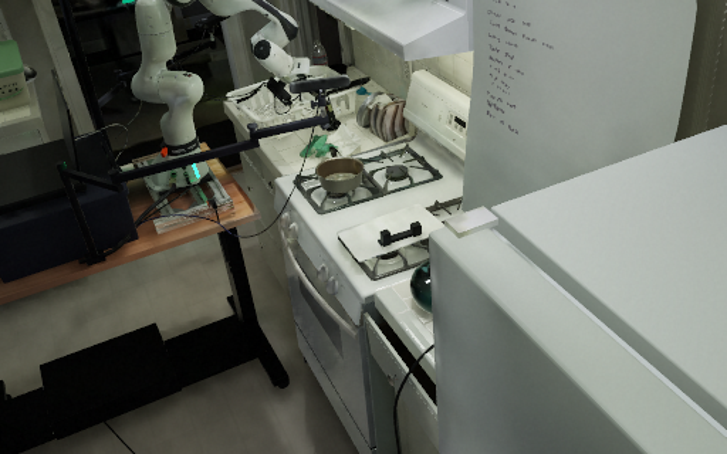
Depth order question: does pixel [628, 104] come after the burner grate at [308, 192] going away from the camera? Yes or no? no
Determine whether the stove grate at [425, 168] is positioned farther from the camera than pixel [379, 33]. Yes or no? yes
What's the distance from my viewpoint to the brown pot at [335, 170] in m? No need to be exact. around 2.5 m
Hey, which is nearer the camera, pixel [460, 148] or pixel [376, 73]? pixel [460, 148]
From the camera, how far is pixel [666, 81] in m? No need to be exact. around 1.2 m
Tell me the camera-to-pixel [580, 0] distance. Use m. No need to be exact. around 1.3 m
